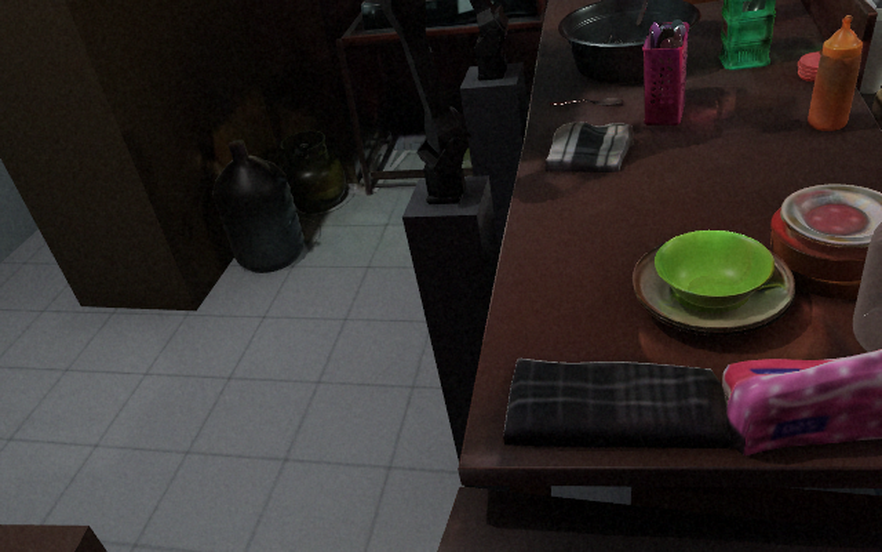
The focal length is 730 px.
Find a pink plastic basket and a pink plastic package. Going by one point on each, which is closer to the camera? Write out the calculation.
Pink plastic basket: pixel (673, 111), depth ≈ 141.9 cm
Pink plastic package: pixel (800, 399), depth ≈ 75.9 cm
Depths: 75.9 < 141.9
Answer: pink plastic package
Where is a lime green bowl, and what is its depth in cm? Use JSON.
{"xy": [720, 269], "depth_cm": 101.7}
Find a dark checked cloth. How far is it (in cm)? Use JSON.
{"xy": [568, 399], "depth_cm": 87.6}
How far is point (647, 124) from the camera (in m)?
1.456
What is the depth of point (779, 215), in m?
1.027
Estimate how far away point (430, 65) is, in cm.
120.5
